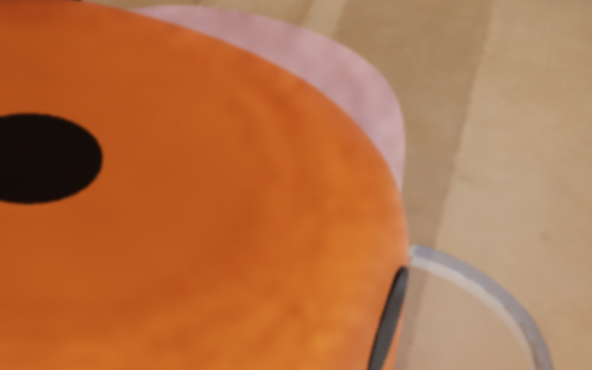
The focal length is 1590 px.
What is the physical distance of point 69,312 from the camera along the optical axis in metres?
0.163

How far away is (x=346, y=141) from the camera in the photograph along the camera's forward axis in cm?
19.4

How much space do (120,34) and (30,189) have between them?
3.3cm

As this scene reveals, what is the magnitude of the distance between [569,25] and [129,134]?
14.23 inches

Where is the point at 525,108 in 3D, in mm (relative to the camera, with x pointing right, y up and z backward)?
(71, 24, -486)

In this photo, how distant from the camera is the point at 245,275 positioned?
0.170 m

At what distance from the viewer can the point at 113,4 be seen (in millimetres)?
514

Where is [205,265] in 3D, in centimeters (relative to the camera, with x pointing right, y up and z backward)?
(-1.0, -0.9, -17.1)

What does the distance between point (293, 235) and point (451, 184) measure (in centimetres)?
27.9

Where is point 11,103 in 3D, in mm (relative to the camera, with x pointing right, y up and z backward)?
(-33, 10, -190)

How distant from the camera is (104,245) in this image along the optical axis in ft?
0.562

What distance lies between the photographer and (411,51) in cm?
50.6

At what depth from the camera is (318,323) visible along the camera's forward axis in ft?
0.559

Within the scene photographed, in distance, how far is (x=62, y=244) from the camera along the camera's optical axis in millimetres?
171

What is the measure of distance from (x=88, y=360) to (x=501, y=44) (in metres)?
0.371

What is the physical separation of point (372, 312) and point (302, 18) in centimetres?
33.8

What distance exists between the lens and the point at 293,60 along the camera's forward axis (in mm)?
349
